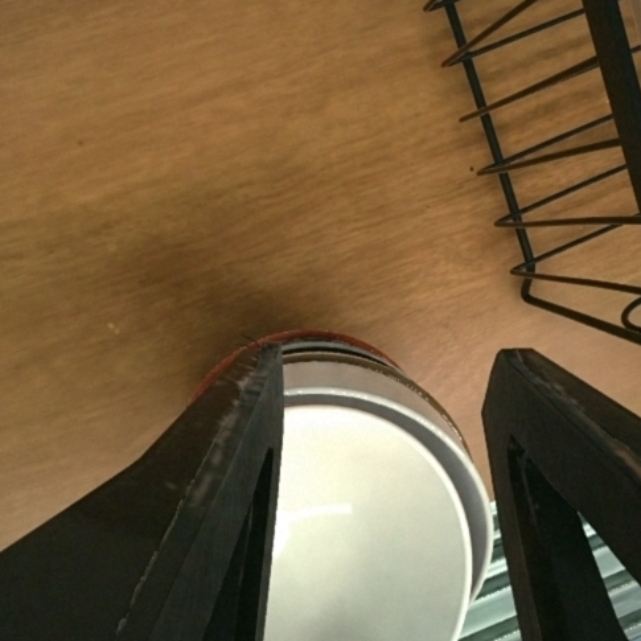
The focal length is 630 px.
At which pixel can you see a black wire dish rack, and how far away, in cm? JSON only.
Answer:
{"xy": [595, 3], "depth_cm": 17.7}

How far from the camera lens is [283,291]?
12.89 inches

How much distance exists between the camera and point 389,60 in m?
0.320

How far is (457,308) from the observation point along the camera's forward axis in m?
0.344

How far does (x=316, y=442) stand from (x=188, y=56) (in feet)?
0.644

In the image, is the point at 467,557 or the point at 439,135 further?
the point at 439,135

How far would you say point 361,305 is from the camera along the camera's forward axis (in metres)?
0.335

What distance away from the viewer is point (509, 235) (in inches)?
13.51

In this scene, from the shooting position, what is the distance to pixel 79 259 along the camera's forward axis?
30.9 centimetres

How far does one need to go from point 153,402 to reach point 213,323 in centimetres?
5.1

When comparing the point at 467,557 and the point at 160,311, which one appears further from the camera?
the point at 160,311

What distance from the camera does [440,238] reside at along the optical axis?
33.7 cm

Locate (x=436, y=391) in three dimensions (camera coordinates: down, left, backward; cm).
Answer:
(3.9, -6.4, -34.9)

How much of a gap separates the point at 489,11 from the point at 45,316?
0.271 meters

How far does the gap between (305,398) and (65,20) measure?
0.207m

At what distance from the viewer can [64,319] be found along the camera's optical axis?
0.312 meters

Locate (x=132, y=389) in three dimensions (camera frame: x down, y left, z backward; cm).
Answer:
(3.5, 9.5, -32.2)
